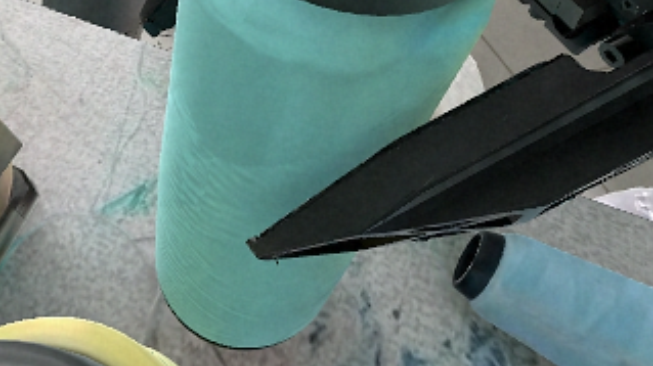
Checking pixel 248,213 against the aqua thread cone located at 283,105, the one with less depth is the aqua thread cone located at 283,105.
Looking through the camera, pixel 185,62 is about 7.8 centimeters away.
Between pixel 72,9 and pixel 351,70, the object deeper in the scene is pixel 72,9.
